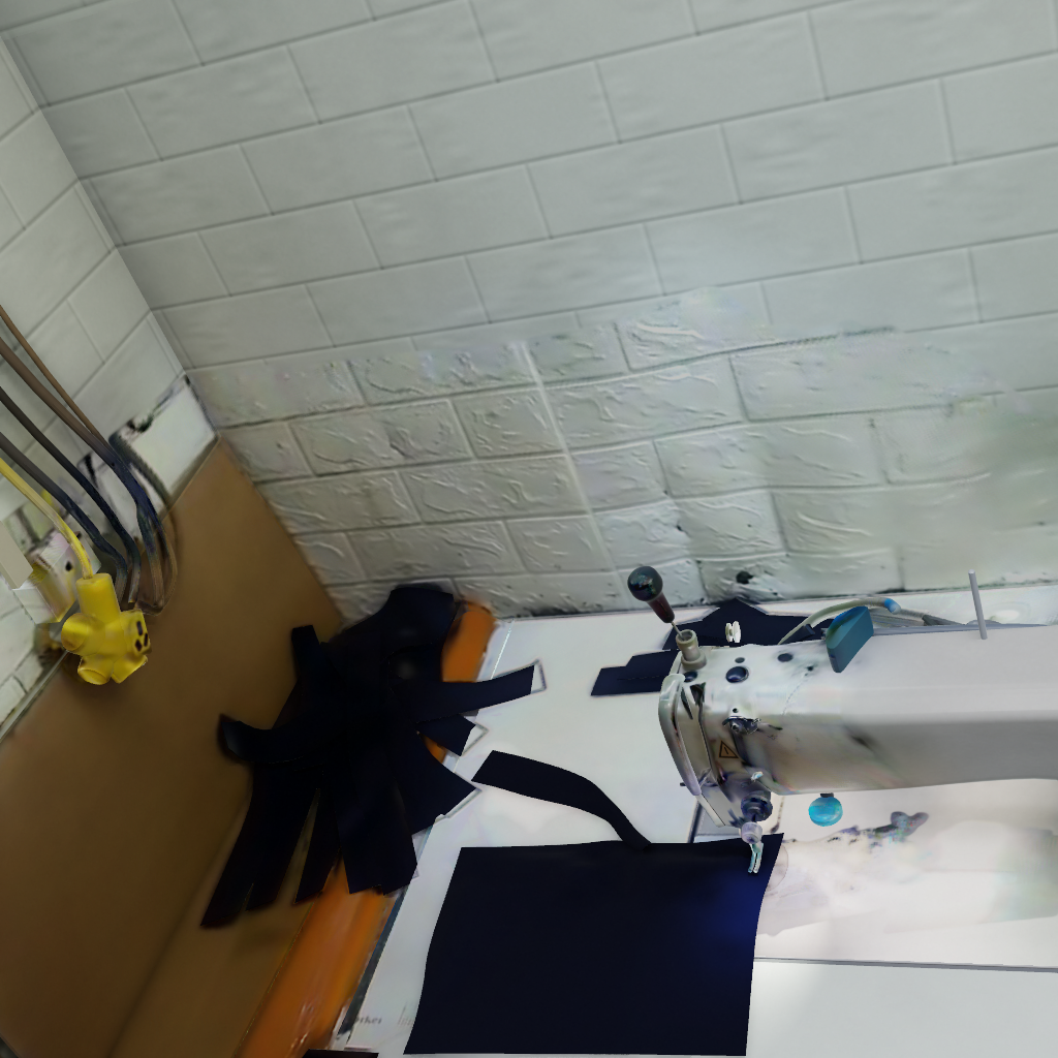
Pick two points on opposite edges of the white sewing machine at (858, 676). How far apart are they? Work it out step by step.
Real size ≈ 14.3 cm
Opposite edges: (844, 602), (881, 790)
Size in pixels = √((881 - 844)² + (790 - 602)²) = 192 px
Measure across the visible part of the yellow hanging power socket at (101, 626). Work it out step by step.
Real size ≈ 9.3 cm
Opposite edges: (76, 580), (128, 676)
Size in pixels = √((128 - 76)² + (676 - 580)²) = 109 px
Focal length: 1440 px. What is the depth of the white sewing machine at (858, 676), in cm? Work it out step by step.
Distance = focal length · real size / size in pixels = 1440 · 14.3 / 192 = 107.2 cm
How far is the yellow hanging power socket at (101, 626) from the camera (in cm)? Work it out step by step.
Distance = focal length · real size / size in pixels = 1440 · 9.3 / 109 = 122.9 cm
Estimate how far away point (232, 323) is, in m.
1.410
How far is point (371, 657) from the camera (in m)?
1.529
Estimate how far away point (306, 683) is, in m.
1.531
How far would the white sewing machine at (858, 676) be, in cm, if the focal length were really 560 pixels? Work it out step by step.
Distance = focal length · real size / size in pixels = 560 · 14.3 / 192 = 41.7 cm
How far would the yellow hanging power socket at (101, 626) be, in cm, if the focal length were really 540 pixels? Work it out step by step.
Distance = focal length · real size / size in pixels = 540 · 9.3 / 109 = 46.1 cm
